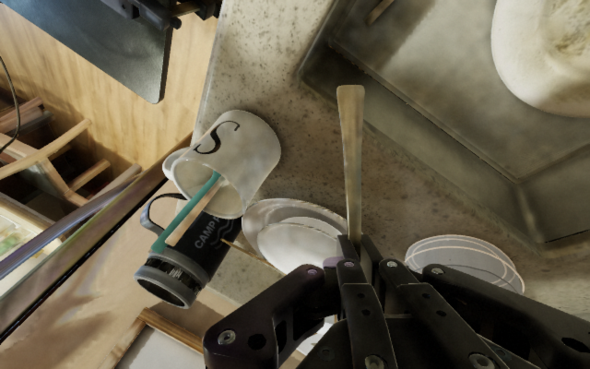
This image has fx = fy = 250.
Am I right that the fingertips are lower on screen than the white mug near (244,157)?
Yes.
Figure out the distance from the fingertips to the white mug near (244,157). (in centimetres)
The straight-line distance between the gripper tips and the white mug near (244,157) is 16.0 centimetres.
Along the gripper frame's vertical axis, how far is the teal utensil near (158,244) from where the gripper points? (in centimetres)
For the arm to point straight at the teal utensil near (158,244), its up/down shift in the end effector's frame is 5.4 centimetres down.
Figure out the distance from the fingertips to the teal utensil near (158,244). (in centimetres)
The straight-line distance between the gripper tips and the teal utensil near (158,244) is 23.9 centimetres.
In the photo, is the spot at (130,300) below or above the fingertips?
In the photo, the spot at (130,300) is below the fingertips.
